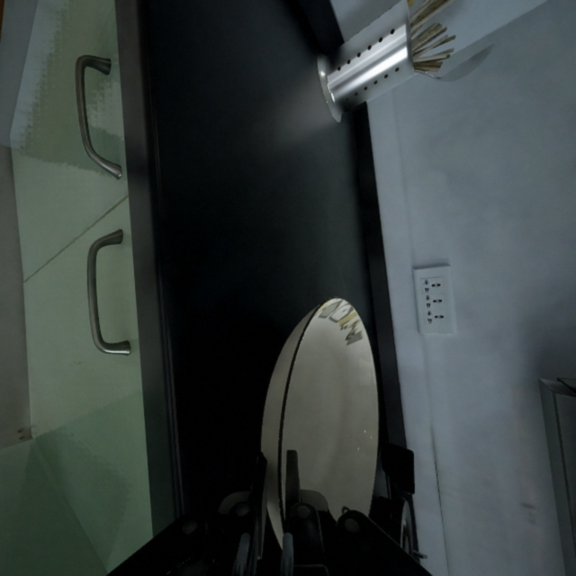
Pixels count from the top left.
Query: 0.13 m forward along the gripper axis — would that still leave it short of the burner grate near (403,461)?
A) Yes B) No
Result: A) Yes
Query: distance left right from fingers to the burner grate near (403,461)?
A) 0.229 m left B) 0.229 m right
Result: B) 0.229 m right
